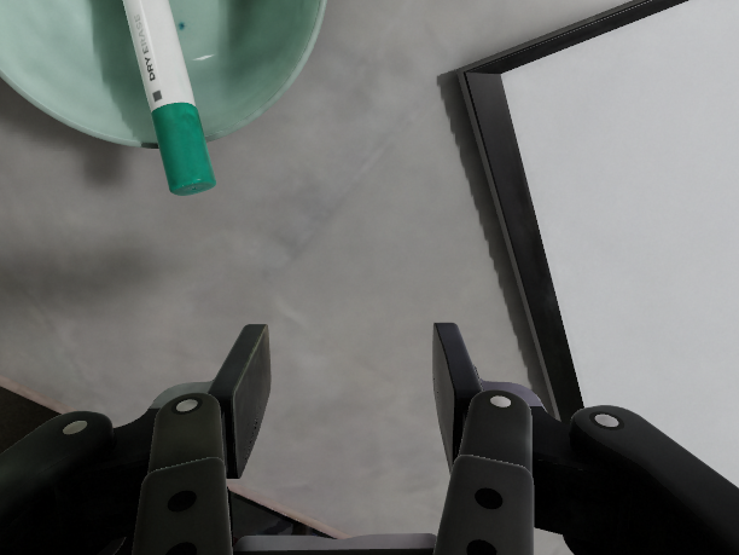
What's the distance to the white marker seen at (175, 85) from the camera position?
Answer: about 19.2 cm
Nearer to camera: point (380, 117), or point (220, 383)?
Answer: point (220, 383)
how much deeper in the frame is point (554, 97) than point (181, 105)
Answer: about 8.2 cm
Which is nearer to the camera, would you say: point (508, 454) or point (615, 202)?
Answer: point (508, 454)
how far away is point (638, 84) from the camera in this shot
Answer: about 27.4 cm
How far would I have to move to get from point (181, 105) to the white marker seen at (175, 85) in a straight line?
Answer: about 0.9 cm
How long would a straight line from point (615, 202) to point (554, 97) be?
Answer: about 8.4 cm
